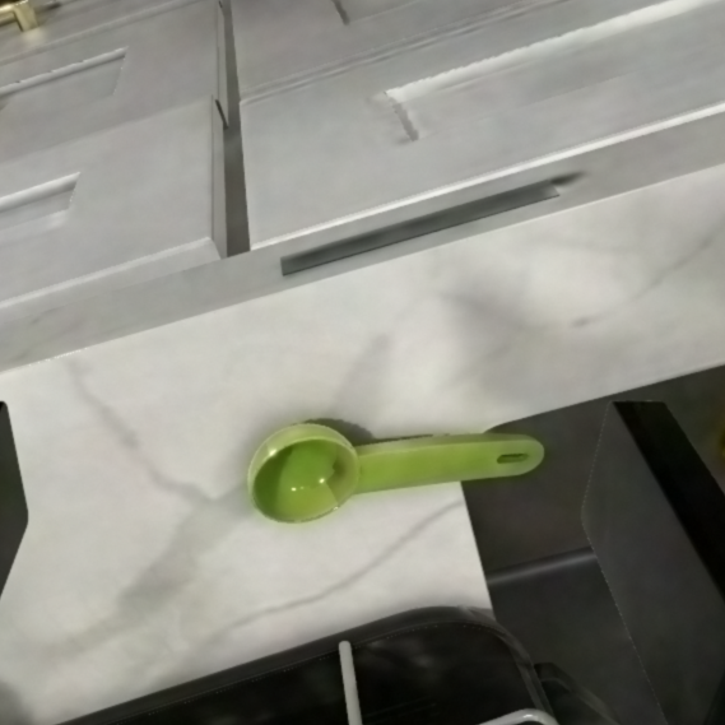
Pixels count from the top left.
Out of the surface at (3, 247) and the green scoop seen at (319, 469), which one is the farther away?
The surface at (3, 247)

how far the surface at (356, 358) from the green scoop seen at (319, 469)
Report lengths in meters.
0.05 meters

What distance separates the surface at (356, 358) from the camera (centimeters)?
31 centimeters

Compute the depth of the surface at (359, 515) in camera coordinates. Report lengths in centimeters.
35 centimeters

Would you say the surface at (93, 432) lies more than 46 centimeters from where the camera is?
No

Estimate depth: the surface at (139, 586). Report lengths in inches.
14 inches

